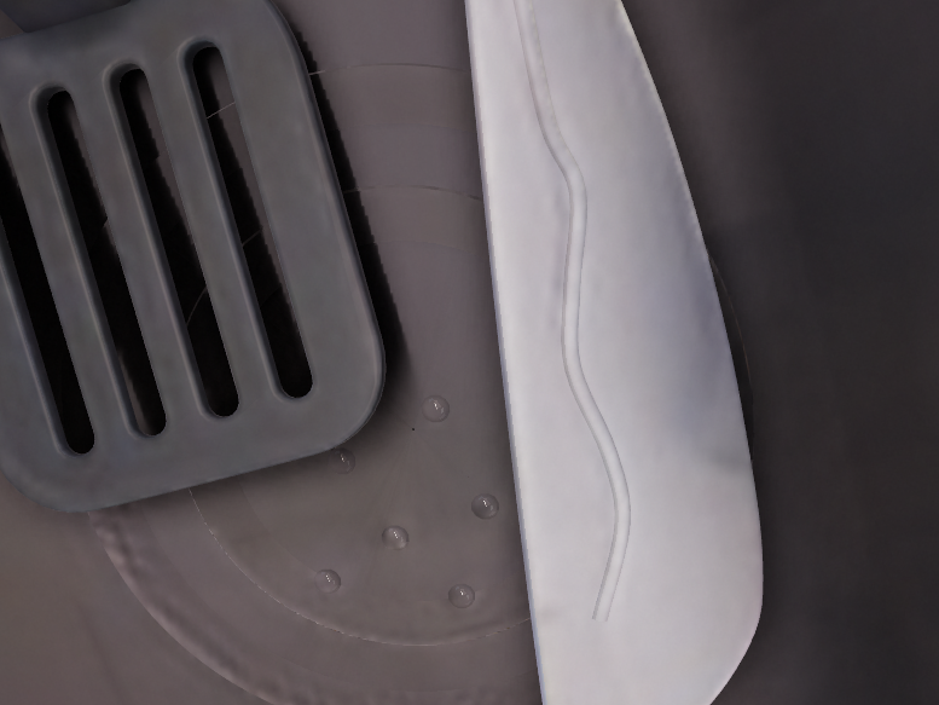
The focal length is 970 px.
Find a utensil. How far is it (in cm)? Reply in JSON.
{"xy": [682, 519], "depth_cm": 8.0}
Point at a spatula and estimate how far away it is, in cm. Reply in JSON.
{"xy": [70, 19], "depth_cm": 7.4}
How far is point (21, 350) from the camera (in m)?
0.077
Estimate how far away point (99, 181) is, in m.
0.075
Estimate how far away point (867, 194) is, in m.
0.081
